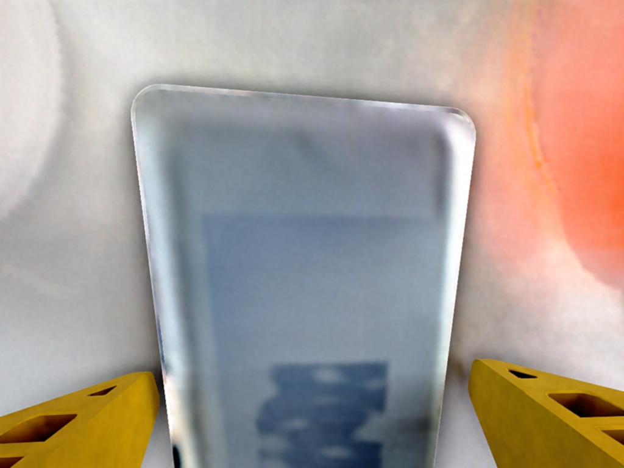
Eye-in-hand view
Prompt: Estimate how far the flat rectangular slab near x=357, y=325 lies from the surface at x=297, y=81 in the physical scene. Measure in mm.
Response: 65 mm

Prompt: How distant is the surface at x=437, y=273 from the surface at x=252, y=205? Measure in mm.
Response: 50 mm

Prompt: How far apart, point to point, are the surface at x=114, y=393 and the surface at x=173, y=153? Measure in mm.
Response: 61 mm

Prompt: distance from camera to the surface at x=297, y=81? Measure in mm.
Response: 75 mm

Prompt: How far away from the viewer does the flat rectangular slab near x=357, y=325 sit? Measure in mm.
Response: 76 mm

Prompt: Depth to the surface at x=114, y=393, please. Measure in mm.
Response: 72 mm

